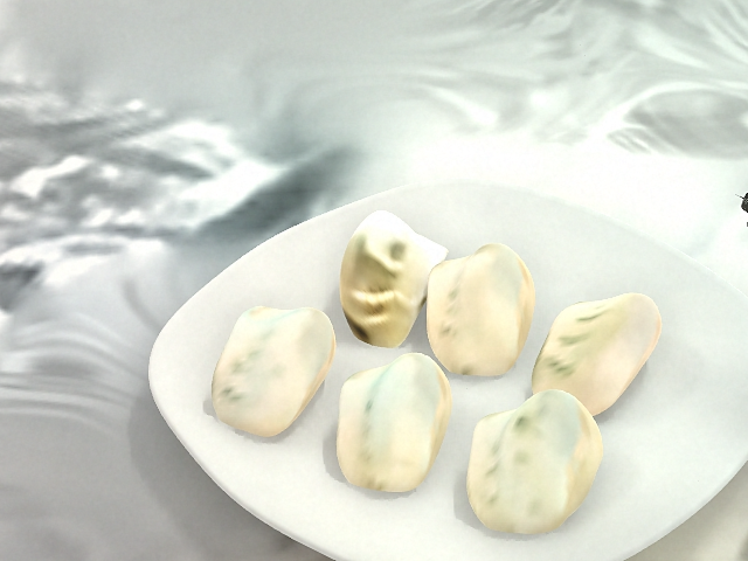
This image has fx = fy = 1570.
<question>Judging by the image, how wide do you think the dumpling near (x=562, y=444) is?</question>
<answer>44 mm</answer>
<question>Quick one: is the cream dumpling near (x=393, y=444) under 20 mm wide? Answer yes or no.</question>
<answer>no</answer>
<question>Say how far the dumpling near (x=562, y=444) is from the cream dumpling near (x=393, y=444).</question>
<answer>50 mm</answer>
